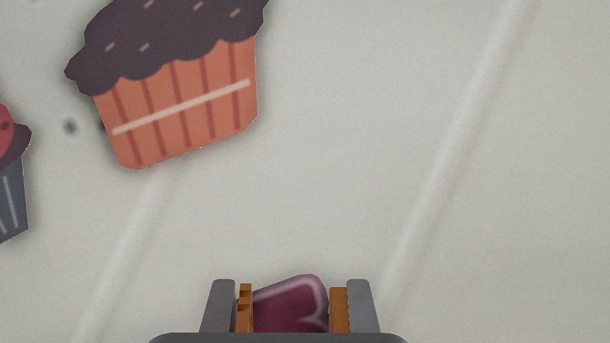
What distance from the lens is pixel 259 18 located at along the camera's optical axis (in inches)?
7.54

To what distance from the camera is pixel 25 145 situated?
19.5cm

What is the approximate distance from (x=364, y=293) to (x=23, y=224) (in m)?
0.092

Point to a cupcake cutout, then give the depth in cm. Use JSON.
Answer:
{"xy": [196, 91], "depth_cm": 19.1}

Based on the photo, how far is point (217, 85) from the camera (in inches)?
7.49

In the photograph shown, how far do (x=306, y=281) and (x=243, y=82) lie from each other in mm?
57

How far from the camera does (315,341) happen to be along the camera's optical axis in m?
0.066

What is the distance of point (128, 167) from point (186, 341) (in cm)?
12.8

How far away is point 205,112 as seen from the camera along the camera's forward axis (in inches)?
7.46

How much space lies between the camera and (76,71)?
0.196m

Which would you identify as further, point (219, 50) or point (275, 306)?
point (219, 50)

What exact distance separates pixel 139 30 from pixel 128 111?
0.020 metres

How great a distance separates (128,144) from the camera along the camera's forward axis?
7.52 inches

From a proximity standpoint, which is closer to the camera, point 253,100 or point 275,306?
point 275,306

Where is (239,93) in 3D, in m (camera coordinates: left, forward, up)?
(0.015, 0.189, 0.018)

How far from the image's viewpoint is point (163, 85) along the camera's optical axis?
7.56 inches

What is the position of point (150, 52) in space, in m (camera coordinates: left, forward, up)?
(0.037, 0.194, 0.029)
